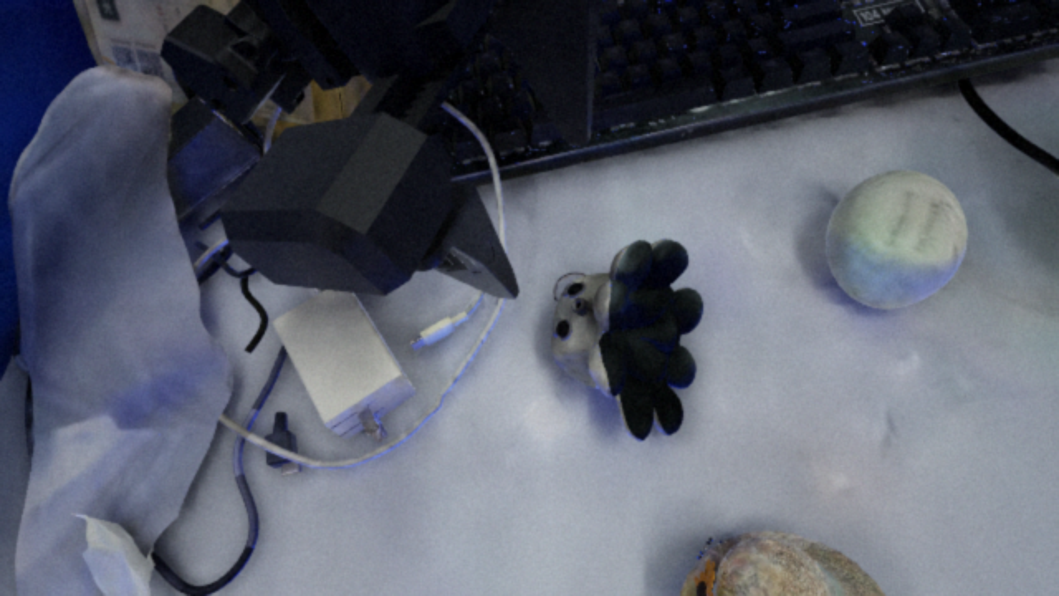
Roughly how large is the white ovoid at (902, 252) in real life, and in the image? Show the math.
True span: about 6.7 cm
Edge pixels: (866, 179), (925, 297)
Apparent span = sqrt((925 - 866)^2 + (297 - 179)^2) = 132 px
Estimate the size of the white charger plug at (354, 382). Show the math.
True span: about 8.2 cm
Edge pixels: (304, 302), (387, 434)
Apparent span = sqrt((387 - 304)^2 + (434 - 302)^2) = 156 px
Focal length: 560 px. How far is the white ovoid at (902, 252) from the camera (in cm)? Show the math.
Depth = focal length * true span / apparent span = 560 * 6.7 / 132 = 28.4 cm
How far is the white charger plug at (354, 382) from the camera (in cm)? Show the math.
Depth = focal length * true span / apparent span = 560 * 8.2 / 156 = 29.4 cm
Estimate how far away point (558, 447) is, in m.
0.281
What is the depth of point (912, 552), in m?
0.247
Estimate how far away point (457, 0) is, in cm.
15.5
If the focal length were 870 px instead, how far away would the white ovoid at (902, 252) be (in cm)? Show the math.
Depth = focal length * true span / apparent span = 870 * 6.7 / 132 = 44.2 cm
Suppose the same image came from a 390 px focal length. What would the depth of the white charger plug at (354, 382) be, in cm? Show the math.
Depth = focal length * true span / apparent span = 390 * 8.2 / 156 = 20.5 cm
